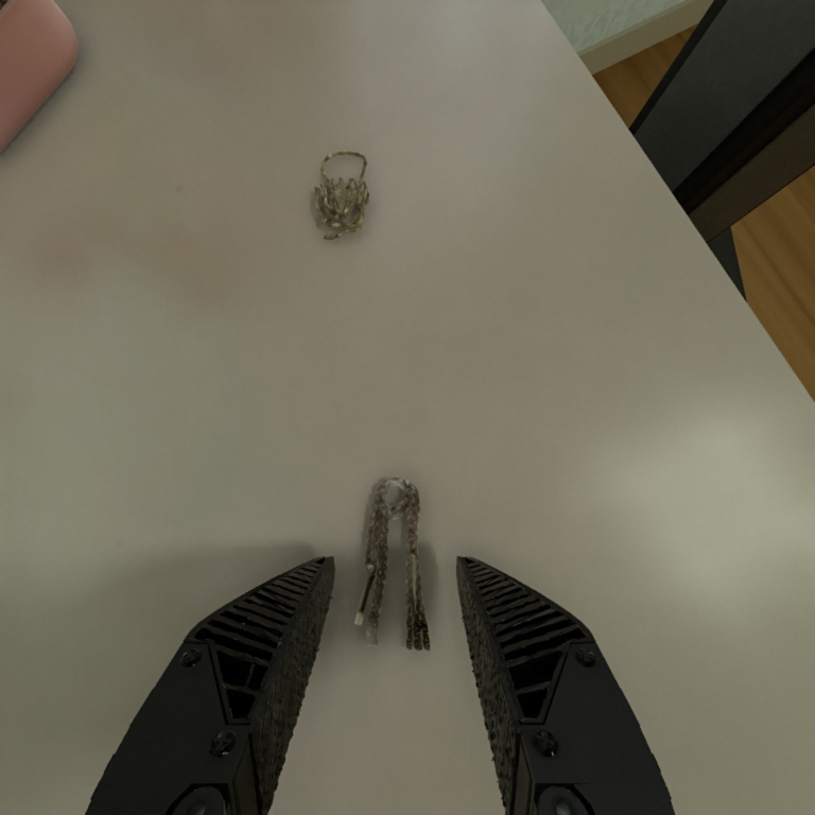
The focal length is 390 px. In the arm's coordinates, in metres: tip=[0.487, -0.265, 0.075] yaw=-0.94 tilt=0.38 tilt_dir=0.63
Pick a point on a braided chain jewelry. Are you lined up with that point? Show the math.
Braided chain jewelry: pixel (385, 515)
Where the gripper would land: (396, 555)
Gap right in the image ~ -0.004 m
Gap up in the image ~ 0.017 m
Image right, in the arm's axes = (cos(yaw), sin(yaw)) = (cos(-0.94), sin(-0.94)) = (0.590, -0.808)
Image up, in the arm's axes = (-sin(yaw), cos(yaw)) = (0.808, 0.590)
Move = gap right * image right + gap up * image up = -0.004 * (0.590, -0.808) + 0.017 * (0.808, 0.590) = (0.011, 0.013) m
Goal = tip + move = (0.487, -0.265) + (0.011, 0.013) = (0.498, -0.252) m
Distance to move = sqrt(0.011**2 + 0.013**2) = 0.017 m
Lined up (within 0.02 m)? 0.017 < 0.02, so yes
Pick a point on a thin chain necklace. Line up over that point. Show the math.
Thin chain necklace: pixel (343, 198)
Where the gripper would land: (396, 555)
Gap right in the image ~ -0.023 m
Gap up in the image ~ 0.155 m
Image right, in the arm's axes = (cos(yaw), sin(yaw)) = (cos(-0.94), sin(-0.94)) = (0.590, -0.808)
Image up, in the arm's axes = (-sin(yaw), cos(yaw)) = (0.808, 0.590)
Move = gap right * image right + gap up * image up = -0.023 * (0.590, -0.808) + 0.155 * (0.808, 0.590) = (0.112, 0.110) m
Goal = tip + move = (0.487, -0.265) + (0.112, 0.110) = (0.599, -0.155) m
Distance to move = sqrt(0.112**2 + 0.110**2) = 0.157 m
Lined up to begin with (within 0.02 m)? 0.157 >= 0.02, so no
